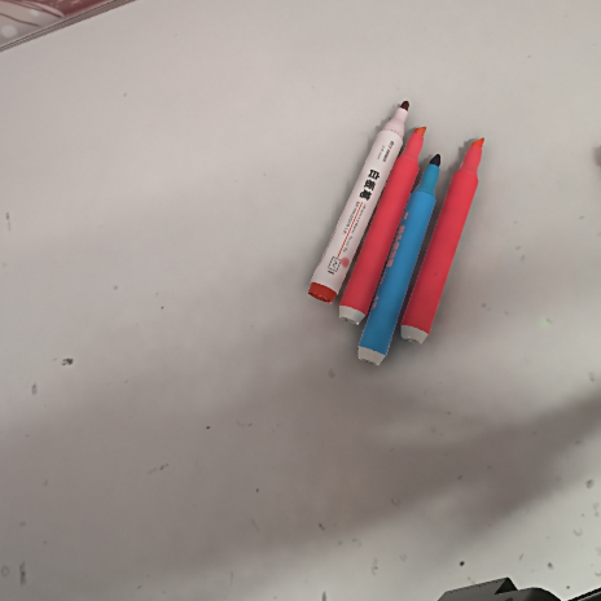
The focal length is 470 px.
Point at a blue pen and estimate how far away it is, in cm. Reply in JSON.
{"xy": [385, 323], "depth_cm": 24.2}
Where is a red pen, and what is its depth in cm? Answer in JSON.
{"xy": [416, 310], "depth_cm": 24.1}
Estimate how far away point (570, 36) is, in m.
0.29
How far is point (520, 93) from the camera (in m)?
0.29
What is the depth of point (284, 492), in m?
0.24
